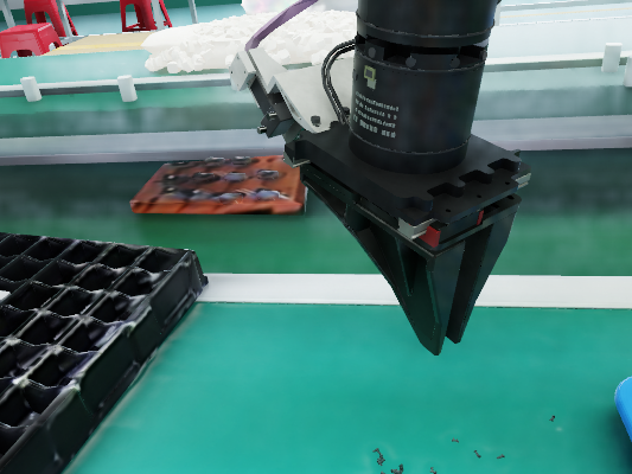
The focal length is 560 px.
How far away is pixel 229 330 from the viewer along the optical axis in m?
0.441

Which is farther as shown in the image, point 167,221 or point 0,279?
point 167,221

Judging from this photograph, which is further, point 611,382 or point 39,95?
point 39,95

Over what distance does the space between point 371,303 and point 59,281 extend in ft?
0.877

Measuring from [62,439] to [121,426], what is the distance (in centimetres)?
4.0

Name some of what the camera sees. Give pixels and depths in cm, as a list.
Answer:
- flat orange-red block (230, 196): 63.7 cm

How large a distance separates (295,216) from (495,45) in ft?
2.476

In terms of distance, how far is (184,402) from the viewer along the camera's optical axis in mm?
380

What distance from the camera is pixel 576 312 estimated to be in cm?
42.2

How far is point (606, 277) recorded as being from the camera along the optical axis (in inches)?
17.82

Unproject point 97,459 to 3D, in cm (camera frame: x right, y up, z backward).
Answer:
(-13.5, -13.8, -34.6)

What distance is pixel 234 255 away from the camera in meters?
0.564

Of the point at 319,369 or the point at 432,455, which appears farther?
the point at 319,369

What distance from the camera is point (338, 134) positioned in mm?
280

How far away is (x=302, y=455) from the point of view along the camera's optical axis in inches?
13.15

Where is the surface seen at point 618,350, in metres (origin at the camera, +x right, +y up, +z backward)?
(0.208, -0.078, -0.384)

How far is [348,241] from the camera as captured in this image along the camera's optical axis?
0.567 meters

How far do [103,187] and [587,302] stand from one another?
1.943 feet
